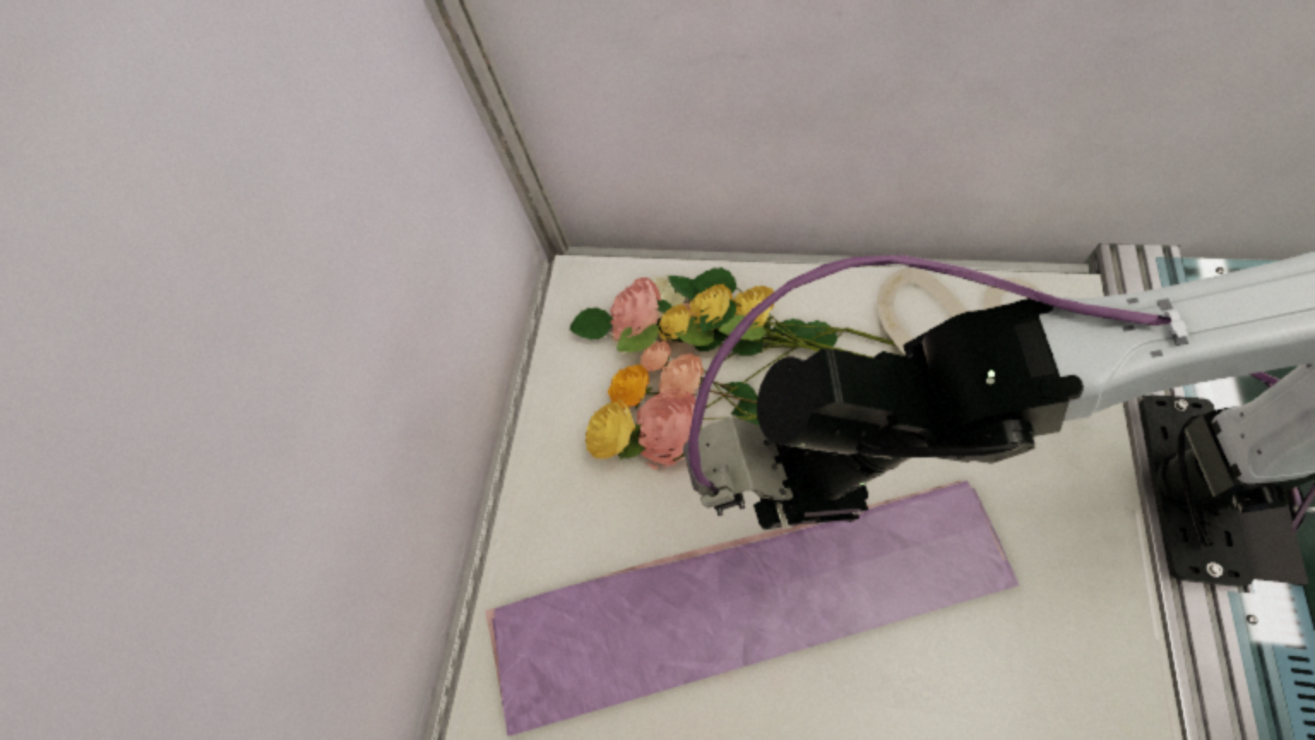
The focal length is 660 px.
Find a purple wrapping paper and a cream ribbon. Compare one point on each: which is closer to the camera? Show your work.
Purple wrapping paper: at (723, 622), depth ~ 69.2 cm
Cream ribbon: at (889, 310), depth ~ 82.5 cm
Depths: 69.2 < 82.5
Closer to the camera: purple wrapping paper
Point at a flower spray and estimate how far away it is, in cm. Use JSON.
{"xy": [682, 292], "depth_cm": 83.8}
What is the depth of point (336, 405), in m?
0.530
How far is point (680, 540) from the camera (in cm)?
74.4
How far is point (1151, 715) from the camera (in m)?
0.619
